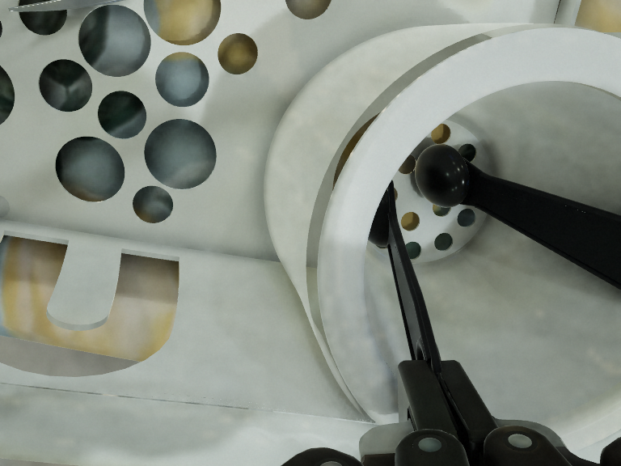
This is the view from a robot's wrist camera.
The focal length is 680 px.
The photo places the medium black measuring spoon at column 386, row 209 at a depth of 24 centimeters.
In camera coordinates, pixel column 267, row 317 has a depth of 22 centimeters.
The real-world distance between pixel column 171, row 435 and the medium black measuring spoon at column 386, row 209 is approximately 11 centimeters.
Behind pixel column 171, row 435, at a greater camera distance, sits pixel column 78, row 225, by 8 centimeters.
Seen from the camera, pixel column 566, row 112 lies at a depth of 20 centimeters.
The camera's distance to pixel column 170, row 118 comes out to 24 centimeters.
